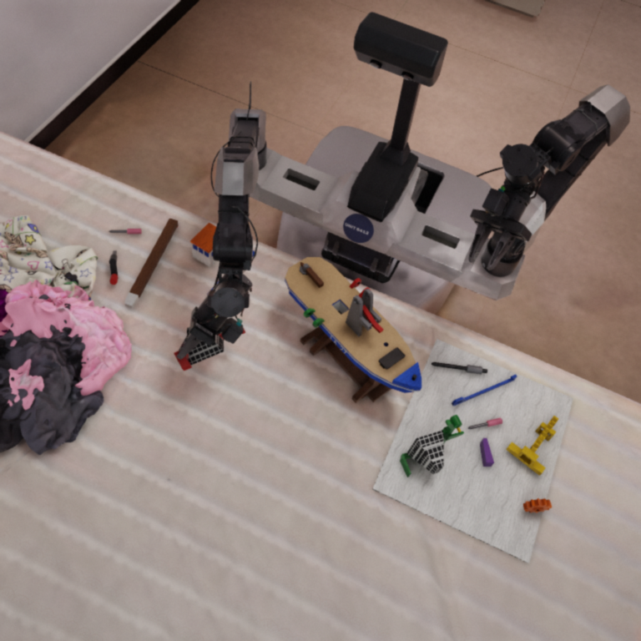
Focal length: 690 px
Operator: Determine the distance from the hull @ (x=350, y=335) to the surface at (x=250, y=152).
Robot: 0.42 metres
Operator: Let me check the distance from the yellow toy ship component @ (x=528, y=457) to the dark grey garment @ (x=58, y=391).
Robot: 0.96 metres
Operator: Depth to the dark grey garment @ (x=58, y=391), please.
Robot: 1.37 metres
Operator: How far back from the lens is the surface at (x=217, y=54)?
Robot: 2.71 metres
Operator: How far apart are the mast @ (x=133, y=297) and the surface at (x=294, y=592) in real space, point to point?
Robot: 0.73 metres
